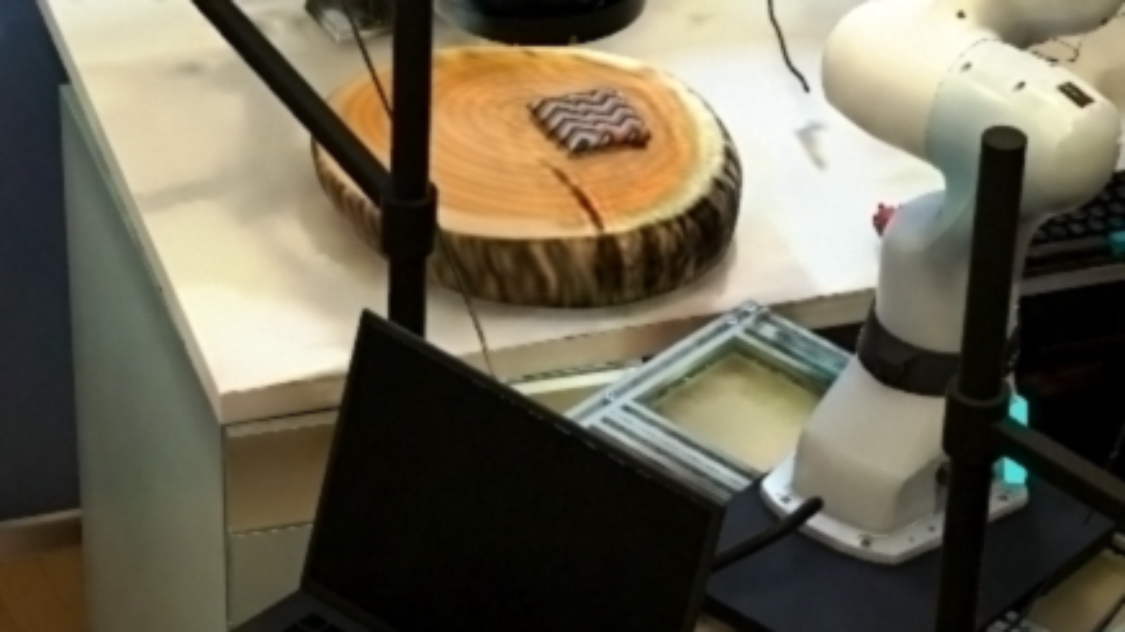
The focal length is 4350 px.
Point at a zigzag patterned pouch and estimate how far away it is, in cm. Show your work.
Pixel: (586, 119)
Opposite edges: (544, 128), (636, 112)
Apparent span = √((636 − 544)² + (128 − 112)²) = 93 px
Real span ≈ 8.4 cm
Distance from the camera = focal length × real span ÷ apparent span = 4350 × 8.4 ÷ 93 = 392.9 cm
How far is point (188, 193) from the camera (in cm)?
395.7
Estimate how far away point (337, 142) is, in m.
3.41
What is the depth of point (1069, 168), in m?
3.27
